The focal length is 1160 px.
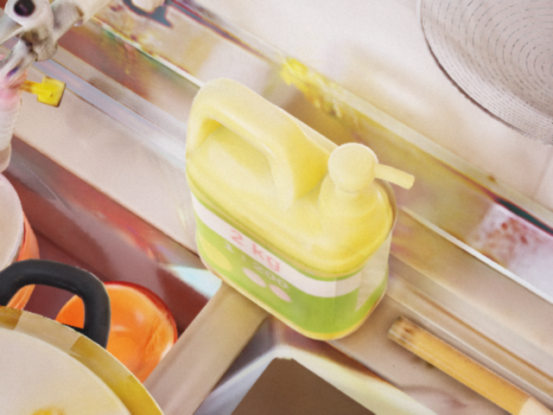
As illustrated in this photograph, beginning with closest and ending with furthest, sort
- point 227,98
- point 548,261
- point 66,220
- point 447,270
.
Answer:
point 227,98 < point 548,261 < point 447,270 < point 66,220

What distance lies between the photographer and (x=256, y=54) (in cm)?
88.4

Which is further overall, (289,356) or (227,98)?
(289,356)

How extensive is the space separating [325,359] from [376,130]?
21.6 cm

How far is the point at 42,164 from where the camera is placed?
103.0 centimetres

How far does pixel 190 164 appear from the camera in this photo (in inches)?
32.14

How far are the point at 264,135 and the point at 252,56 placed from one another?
0.154 meters

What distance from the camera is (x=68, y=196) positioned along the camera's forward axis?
1.062 m

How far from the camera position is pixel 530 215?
820 mm

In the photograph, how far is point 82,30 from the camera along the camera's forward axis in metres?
0.975

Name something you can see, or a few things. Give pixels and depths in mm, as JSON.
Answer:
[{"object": "wooden spoon", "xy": [435, 354], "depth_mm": 895}, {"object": "yellow detergent bottle", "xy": [251, 236], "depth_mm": 809}]

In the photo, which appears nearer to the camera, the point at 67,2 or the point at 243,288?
the point at 67,2

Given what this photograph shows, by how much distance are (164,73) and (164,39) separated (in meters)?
0.032

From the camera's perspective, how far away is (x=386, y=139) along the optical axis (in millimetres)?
853

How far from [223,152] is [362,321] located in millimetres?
200

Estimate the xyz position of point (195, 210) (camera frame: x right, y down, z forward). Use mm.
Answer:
(-60, 2, 861)

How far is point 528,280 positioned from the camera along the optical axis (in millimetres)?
830

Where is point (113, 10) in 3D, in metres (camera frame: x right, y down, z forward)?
(-0.130, -0.157, 0.931)
